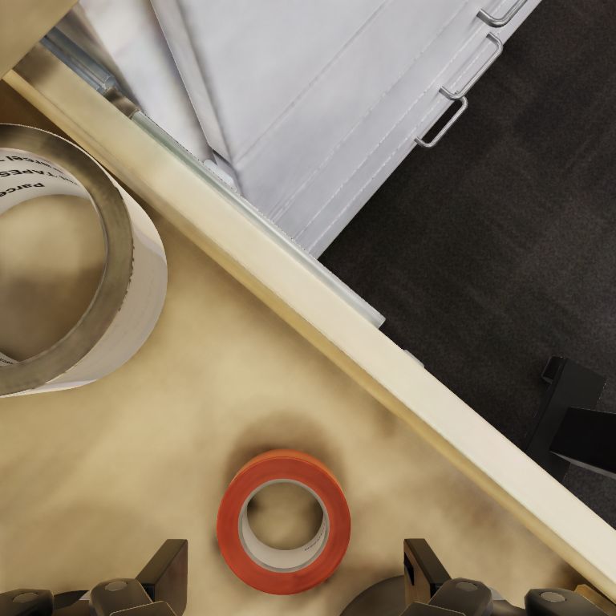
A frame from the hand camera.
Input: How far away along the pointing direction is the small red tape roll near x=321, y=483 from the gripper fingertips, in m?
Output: Estimated 0.025 m.
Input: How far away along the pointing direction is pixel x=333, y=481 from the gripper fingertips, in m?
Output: Estimated 0.025 m.
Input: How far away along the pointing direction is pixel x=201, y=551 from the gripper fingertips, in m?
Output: Estimated 0.044 m.
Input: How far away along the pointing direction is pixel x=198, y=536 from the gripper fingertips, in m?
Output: Estimated 0.044 m.
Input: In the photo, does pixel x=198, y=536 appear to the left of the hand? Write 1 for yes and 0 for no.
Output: 1
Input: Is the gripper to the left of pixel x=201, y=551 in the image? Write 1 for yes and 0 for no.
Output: 0
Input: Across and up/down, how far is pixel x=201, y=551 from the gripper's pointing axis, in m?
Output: The in-plane displacement from the gripper axis to pixel x=201, y=551 amounts to 0.040 m to the left and 0.011 m down.
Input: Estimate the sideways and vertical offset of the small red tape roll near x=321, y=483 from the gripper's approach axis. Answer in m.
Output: Go 0.010 m to the right and 0.021 m up.
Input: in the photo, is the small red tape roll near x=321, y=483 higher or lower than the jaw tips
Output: The small red tape roll near x=321, y=483 is higher in the photo.
